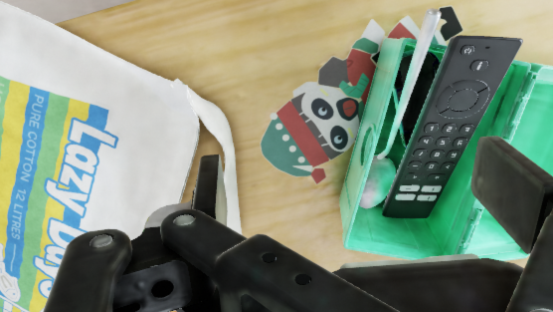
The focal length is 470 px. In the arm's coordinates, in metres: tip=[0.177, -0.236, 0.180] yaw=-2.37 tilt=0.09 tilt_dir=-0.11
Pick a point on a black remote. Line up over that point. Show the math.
Black remote: at (434, 134)
Spot straight below the gripper: (310, 70)
Gap right in the image: about 0.071 m
Gap up in the image: about -0.033 m
Image right, in the arm's axes = (cos(yaw), sin(yaw)) = (cos(-2.37), sin(-2.37)) = (-0.717, -0.697)
Image up, in the arm's axes = (-sin(yaw), cos(yaw)) = (0.697, -0.717)
Move = gap right * image right + gap up * image up = 0.071 * (-0.717, -0.697) + (-0.033) * (0.697, -0.717) = (-0.074, -0.026) m
Target = tip + move = (0.177, -0.236) + (-0.074, -0.026) = (0.103, -0.262) m
Distance to move = sqrt((-0.074)^2 + (-0.026)^2) = 0.078 m
Lined up already (within 0.02 m)? 0.078 >= 0.02, so no
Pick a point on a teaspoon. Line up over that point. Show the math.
Teaspoon: at (377, 174)
Spot straight below the gripper: (310, 70)
Gap right in the image: about 0.048 m
Gap up in the image: about -0.079 m
Image right, in the arm's axes = (cos(yaw), sin(yaw)) = (cos(-2.37), sin(-2.37)) = (-0.717, -0.697)
Image up, in the arm's axes = (-sin(yaw), cos(yaw)) = (0.697, -0.717)
Move = gap right * image right + gap up * image up = 0.048 * (-0.717, -0.697) + (-0.079) * (0.697, -0.717) = (-0.089, 0.023) m
Target = tip + move = (0.177, -0.236) + (-0.089, 0.023) = (0.088, -0.213) m
Distance to move = sqrt((-0.089)^2 + 0.023^2) = 0.092 m
Lined up already (within 0.02 m)? 0.092 >= 0.02, so no
